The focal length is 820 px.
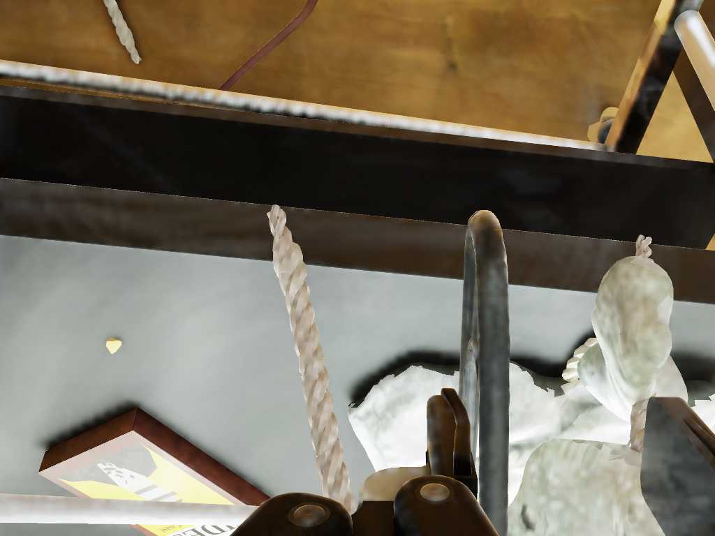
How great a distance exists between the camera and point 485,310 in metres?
0.178

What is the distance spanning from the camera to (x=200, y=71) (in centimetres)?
90.7

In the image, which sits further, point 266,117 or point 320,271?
point 266,117

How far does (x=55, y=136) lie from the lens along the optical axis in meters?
0.703

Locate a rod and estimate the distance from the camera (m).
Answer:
(46, 511), 0.208 m

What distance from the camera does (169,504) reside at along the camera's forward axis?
24.8cm

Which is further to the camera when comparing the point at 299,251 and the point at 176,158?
the point at 176,158

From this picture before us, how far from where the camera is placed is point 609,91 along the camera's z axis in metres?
0.915

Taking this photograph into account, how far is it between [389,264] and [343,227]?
0.133 ft

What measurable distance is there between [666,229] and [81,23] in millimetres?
631

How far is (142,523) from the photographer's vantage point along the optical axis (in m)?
0.239

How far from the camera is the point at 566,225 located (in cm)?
76.4

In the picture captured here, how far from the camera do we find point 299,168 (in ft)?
2.371

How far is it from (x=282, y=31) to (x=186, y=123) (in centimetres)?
22.6

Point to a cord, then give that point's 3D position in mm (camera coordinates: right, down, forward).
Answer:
[311,370], at (-19, 43, 346)

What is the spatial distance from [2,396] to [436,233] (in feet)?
1.067

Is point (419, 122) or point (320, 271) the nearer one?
point (320, 271)

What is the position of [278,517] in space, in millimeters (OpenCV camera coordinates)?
(-11, 35, 115)

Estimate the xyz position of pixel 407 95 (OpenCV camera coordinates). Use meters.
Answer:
(0.056, -0.195, 0.924)
